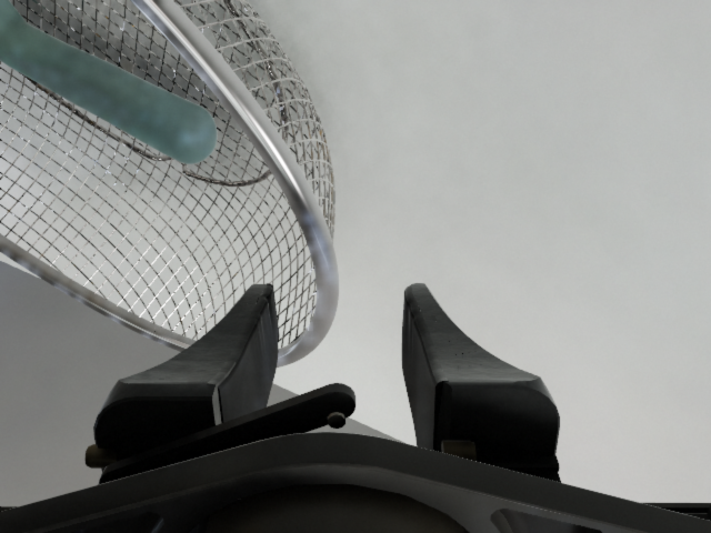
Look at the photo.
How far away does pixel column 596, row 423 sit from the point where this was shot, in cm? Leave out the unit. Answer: 30.9
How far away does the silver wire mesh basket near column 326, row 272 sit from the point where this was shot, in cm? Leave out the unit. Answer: 19.2
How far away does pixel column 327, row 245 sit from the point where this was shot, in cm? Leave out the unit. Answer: 18.5
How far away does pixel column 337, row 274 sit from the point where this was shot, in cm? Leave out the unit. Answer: 19.6
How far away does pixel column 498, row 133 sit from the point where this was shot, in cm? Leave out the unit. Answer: 21.6
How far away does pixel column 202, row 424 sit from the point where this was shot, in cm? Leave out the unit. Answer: 12.7
